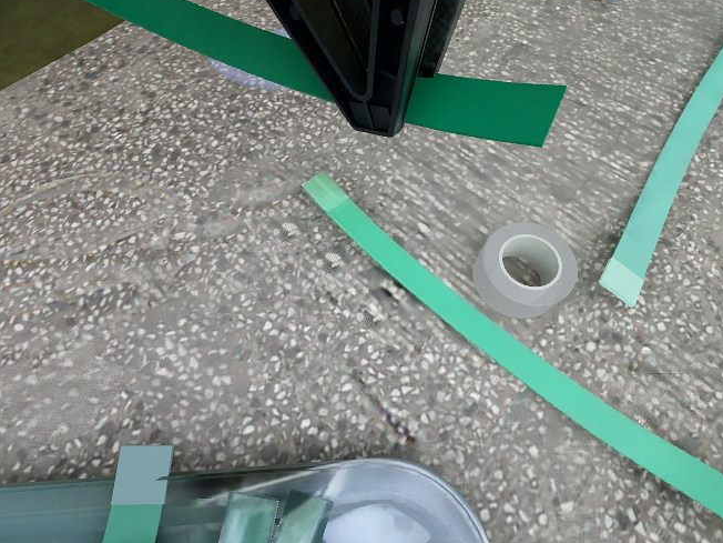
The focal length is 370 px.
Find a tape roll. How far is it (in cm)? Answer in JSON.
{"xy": [551, 265], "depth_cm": 16.7}
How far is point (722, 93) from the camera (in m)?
0.225
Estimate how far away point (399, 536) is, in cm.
12.3
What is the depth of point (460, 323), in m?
0.168
